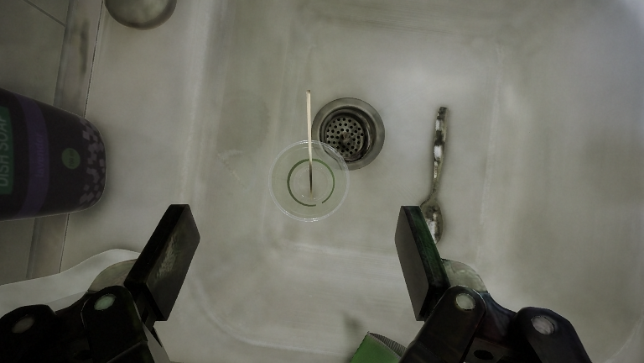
(1) What is the distance between the camera and the clear cup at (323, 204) (cm)? Roughly is fine.
Solution: 41 centimetres
(2) How far in the gripper's pointing direction does the wooden stick lie beyond the fingertips (cm)? Roughly is fine.
Solution: 19 centimetres
(3) I need to center on the clear cup. Shift left or right?
Solution: Right
(4) State the distance between the gripper fingertips and the point at (68, 60). [cm] Roughly is fine.
Solution: 28 centimetres
